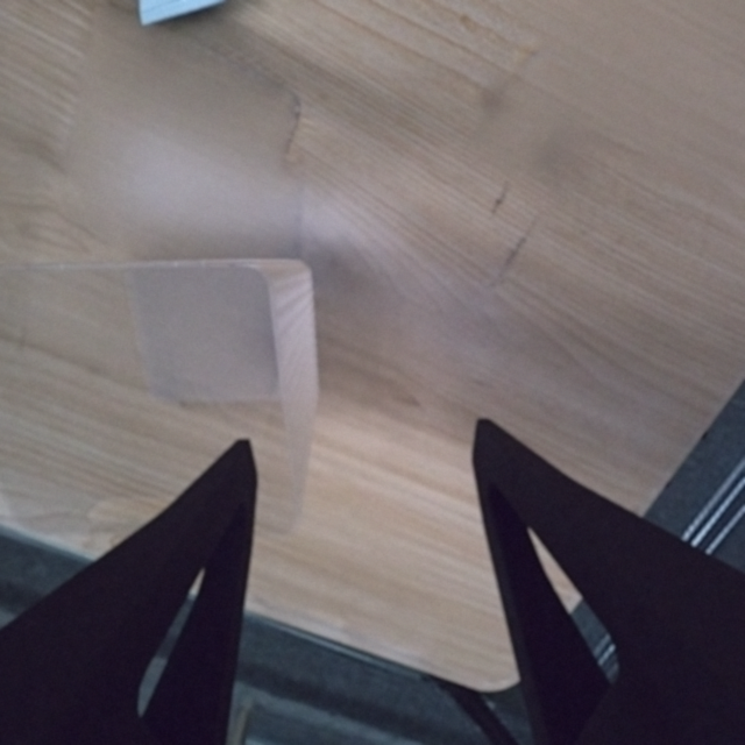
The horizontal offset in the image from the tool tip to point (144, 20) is 0.09m to the left.
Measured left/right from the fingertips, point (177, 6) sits 0.07m to the left.
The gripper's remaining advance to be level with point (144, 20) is 0.17m.
